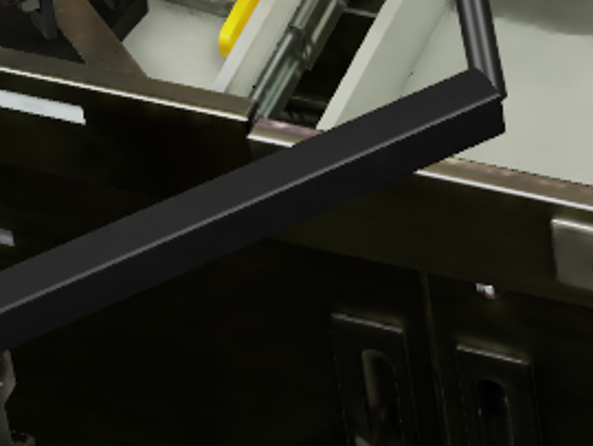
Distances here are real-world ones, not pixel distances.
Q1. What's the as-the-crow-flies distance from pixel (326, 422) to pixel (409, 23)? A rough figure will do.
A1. 0.5 meters

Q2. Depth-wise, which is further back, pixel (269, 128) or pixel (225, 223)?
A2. pixel (269, 128)

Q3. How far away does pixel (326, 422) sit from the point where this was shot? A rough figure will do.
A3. 3.2 meters

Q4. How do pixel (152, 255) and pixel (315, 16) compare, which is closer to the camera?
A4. pixel (152, 255)

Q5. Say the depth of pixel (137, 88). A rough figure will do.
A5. 2.8 meters

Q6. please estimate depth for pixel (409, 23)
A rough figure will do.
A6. 2.8 meters

